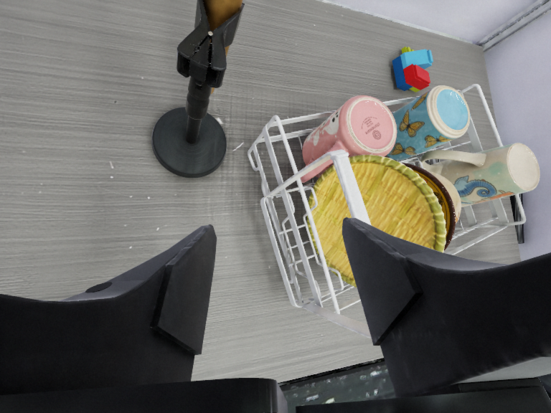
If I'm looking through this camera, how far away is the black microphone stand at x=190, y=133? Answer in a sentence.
The photo places the black microphone stand at x=190, y=133 at a depth of 381 mm.
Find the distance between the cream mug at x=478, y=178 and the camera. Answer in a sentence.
The camera is separated from the cream mug at x=478, y=178 by 439 mm.
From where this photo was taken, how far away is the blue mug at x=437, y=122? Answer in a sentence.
The distance from the camera to the blue mug at x=437, y=122 is 404 mm.
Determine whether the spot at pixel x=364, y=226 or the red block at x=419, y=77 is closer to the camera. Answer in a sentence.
Checking the spot at pixel x=364, y=226 against the red block at x=419, y=77, the one with less depth is the spot at pixel x=364, y=226.
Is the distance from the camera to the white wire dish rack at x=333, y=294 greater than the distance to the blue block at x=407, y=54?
nope
